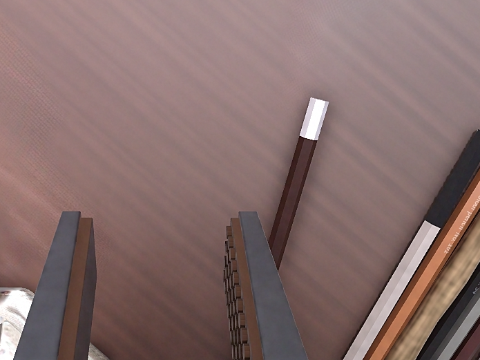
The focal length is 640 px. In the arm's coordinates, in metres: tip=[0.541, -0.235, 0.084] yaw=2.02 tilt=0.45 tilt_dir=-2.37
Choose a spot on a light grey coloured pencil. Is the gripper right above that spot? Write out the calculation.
Light grey coloured pencil: at (402, 274)
Going straight down, the gripper lands at: (200, 167)
Offset right in the image ≈ 0.084 m
Offset up in the image ≈ -0.040 m
Image right, in the arm's axes = (cos(yaw), sin(yaw)) = (cos(2.02), sin(2.02)) = (-0.434, 0.901)
Image up, in the arm's axes = (-sin(yaw), cos(yaw)) = (-0.901, -0.434)
Move = offset right · image right + offset up · image up = 0.084 · (-0.434, 0.901) + (-0.040) · (-0.901, -0.434) = (0.000, 0.093) m
Target = tip + move = (0.541, -0.235) + (0.000, 0.093) = (0.541, -0.142) m
Length of the move = √(0.000² + 0.093²) = 0.093 m
Lined up (within 0.02 m)? 0.093 ≥ 0.02, so no
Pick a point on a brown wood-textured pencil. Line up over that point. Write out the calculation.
Brown wood-textured pencil: at (467, 248)
Going straight down, the gripper lands at: (200, 167)
Offset right in the image ≈ 0.106 m
Offset up in the image ≈ -0.028 m
Image right, in the arm's axes = (cos(yaw), sin(yaw)) = (cos(2.02), sin(2.02)) = (-0.434, 0.901)
Image up, in the arm's axes = (-sin(yaw), cos(yaw)) = (-0.901, -0.434)
Move = offset right · image right + offset up · image up = 0.106 · (-0.434, 0.901) + (-0.028) · (-0.901, -0.434) = (-0.021, 0.108) m
Target = tip + move = (0.541, -0.235) + (-0.021, 0.108) = (0.520, -0.127) m
Length of the move = √((-0.021)² + 0.108²) = 0.110 m
Lined up to begin with (within 0.02 m)? 0.110 ≥ 0.02, so no
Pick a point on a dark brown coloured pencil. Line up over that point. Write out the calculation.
Dark brown coloured pencil: at (294, 173)
Going straight down, the gripper lands at: (200, 167)
Offset right in the image ≈ 0.039 m
Offset up in the image ≈ 0.000 m
Image right, in the arm's axes = (cos(yaw), sin(yaw)) = (cos(2.02), sin(2.02)) = (-0.434, 0.901)
Image up, in the arm's axes = (-sin(yaw), cos(yaw)) = (-0.901, -0.434)
Move = offset right · image right + offset up · image up = 0.039 · (-0.434, 0.901) + 0.000 · (-0.901, -0.434) = (-0.017, 0.035) m
Target = tip + move = (0.541, -0.235) + (-0.017, 0.035) = (0.524, -0.200) m
Length of the move = √((-0.017)² + 0.035²) = 0.039 m
Lined up to begin with (within 0.02 m)? 0.039 ≥ 0.02, so no
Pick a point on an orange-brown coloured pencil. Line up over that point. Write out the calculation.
Orange-brown coloured pencil: at (432, 271)
Going straight down, the gripper lands at: (200, 167)
Offset right in the image ≈ 0.094 m
Offset up in the image ≈ -0.039 m
Image right, in the arm's axes = (cos(yaw), sin(yaw)) = (cos(2.02), sin(2.02)) = (-0.434, 0.901)
Image up, in the arm's axes = (-sin(yaw), cos(yaw)) = (-0.901, -0.434)
Move = offset right · image right + offset up · image up = 0.094 · (-0.434, 0.901) + (-0.039) · (-0.901, -0.434) = (-0.006, 0.102) m
Target = tip + move = (0.541, -0.235) + (-0.006, 0.102) = (0.535, -0.133) m
Length of the move = √((-0.006)² + 0.102²) = 0.102 m
Lined up to begin with (within 0.02 m)? 0.102 ≥ 0.02, so no
